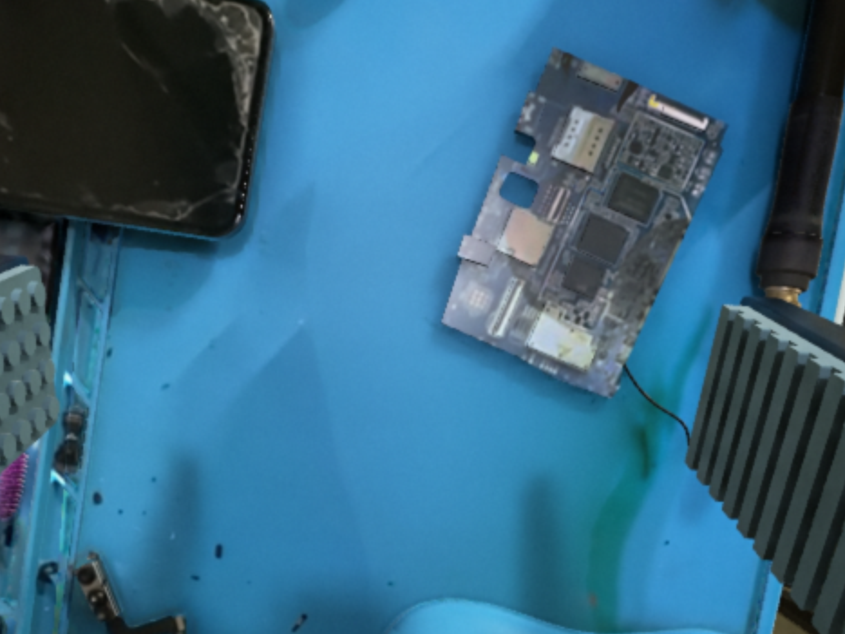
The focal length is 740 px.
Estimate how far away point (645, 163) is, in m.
0.234
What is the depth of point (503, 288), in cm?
23.8
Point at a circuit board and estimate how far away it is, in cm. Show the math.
Position in the image: (567, 254)
Opposite edges: (558, 380), (681, 103)
Apparent span = √((681 - 558)² + (380 - 103)²) = 303 px
Actual span ≈ 9.4 cm
Depth = focal length × actual span / apparent span = 740 × 9.4 / 303 = 23.0 cm
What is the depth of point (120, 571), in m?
0.251
